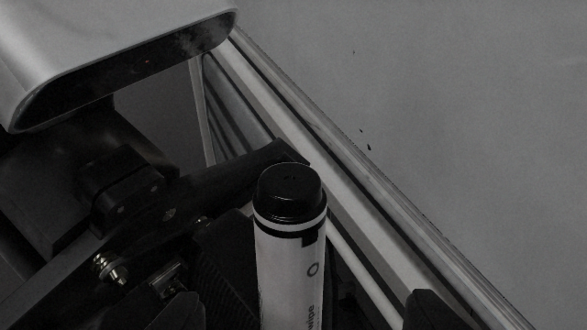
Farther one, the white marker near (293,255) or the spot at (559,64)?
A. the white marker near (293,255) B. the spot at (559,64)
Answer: B
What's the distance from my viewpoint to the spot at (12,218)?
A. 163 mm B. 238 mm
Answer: A
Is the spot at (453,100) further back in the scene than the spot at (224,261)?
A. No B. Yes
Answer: B
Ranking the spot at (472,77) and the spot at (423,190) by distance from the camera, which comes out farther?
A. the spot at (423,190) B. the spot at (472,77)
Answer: A
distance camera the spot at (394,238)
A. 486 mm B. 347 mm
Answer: B
